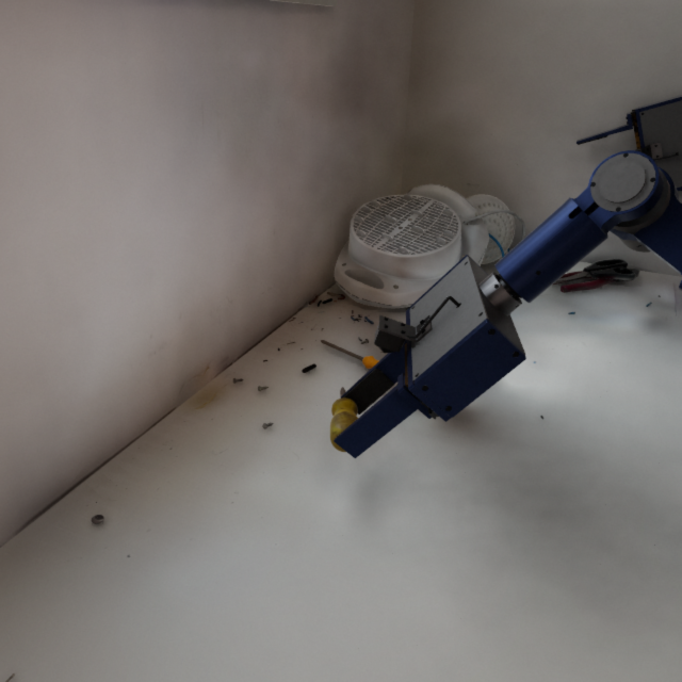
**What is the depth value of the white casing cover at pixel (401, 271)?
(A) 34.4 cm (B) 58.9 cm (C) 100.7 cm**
C

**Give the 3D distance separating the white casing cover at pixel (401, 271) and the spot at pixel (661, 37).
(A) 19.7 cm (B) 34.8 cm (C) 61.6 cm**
C

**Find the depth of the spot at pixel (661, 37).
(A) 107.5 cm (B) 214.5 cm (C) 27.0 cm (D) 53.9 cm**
A

